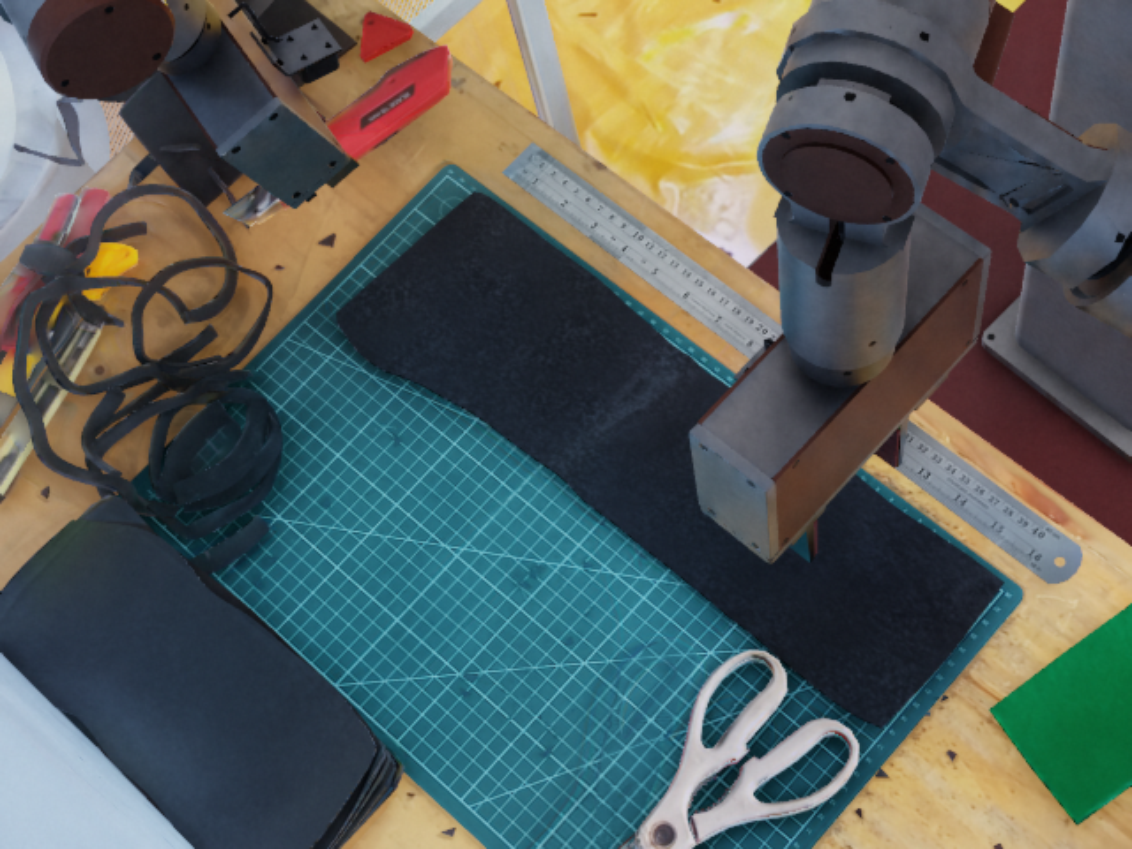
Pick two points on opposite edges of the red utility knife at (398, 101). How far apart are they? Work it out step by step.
True size ≈ 3.5 cm
Edges: (381, 78), (413, 121)
Size in the image = √((413 - 381)² + (121 - 78)²) = 54 px
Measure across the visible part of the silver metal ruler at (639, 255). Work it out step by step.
True size ≈ 2.9 cm
Edges: (629, 269), (656, 233)
Size in the image = √((656 - 629)² + (269 - 233)²) = 45 px
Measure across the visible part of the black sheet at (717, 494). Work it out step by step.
True size ≈ 41.4 cm
Edges: (399, 257), (942, 663)
Size in the image = √((942 - 399)² + (663 - 257)²) = 678 px
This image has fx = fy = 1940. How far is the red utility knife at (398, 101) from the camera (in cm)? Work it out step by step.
Depth = focal length × true size / size in the image = 1940 × 3.5 / 54 = 125.7 cm
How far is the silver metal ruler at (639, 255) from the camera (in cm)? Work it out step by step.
Depth = focal length × true size / size in the image = 1940 × 2.9 / 45 = 125.0 cm
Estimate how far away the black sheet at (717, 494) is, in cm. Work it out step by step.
Depth = focal length × true size / size in the image = 1940 × 41.4 / 678 = 118.5 cm
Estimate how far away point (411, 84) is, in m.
1.20
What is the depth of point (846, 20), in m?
0.70
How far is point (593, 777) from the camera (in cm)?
106.5
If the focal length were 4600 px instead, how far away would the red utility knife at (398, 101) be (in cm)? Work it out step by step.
Depth = focal length × true size / size in the image = 4600 × 3.5 / 54 = 298.1 cm
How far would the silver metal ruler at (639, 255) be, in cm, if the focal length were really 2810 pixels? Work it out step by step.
Depth = focal length × true size / size in the image = 2810 × 2.9 / 45 = 181.1 cm
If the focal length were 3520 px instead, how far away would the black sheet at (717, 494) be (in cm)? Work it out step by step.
Depth = focal length × true size / size in the image = 3520 × 41.4 / 678 = 214.9 cm
